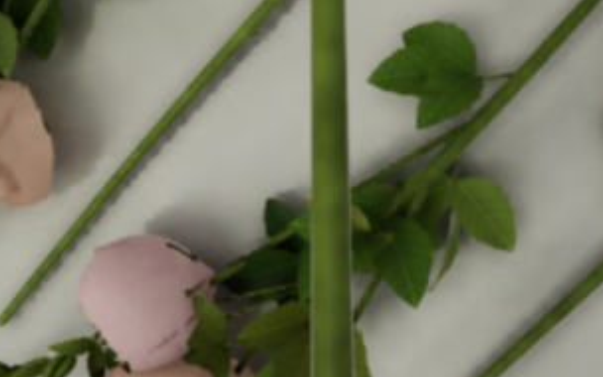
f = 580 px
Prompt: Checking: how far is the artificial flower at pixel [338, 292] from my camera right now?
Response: 8.3 centimeters.

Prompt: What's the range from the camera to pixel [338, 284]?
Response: 8.3 centimeters.

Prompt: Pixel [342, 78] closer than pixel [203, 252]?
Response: Yes.

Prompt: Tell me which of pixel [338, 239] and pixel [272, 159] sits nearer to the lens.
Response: Pixel [338, 239].

